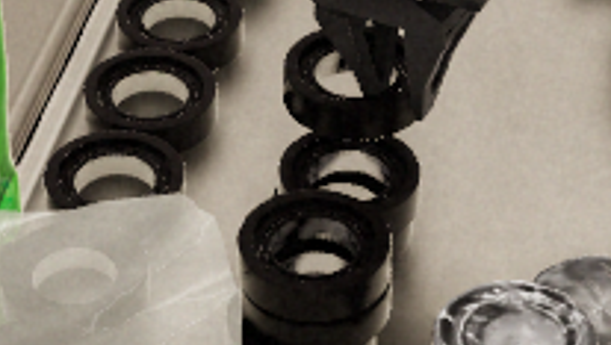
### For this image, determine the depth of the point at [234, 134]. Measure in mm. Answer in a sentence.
As far as I can tell, the point at [234, 134] is 1126 mm from the camera.

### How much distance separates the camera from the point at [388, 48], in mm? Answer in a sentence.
The point at [388, 48] has a depth from the camera of 1022 mm.

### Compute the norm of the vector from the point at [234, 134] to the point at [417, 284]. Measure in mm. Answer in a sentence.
The distance of the point at [234, 134] from the point at [417, 284] is about 154 mm.

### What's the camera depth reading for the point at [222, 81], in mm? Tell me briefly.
The depth of the point at [222, 81] is 1163 mm.

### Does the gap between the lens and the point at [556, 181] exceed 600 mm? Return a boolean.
true

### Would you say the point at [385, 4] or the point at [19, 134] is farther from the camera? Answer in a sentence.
Looking at the point at [385, 4] and the point at [19, 134], the one further back is the point at [19, 134].

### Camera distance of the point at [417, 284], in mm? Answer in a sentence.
The point at [417, 284] lies at roughly 1035 mm from the camera.

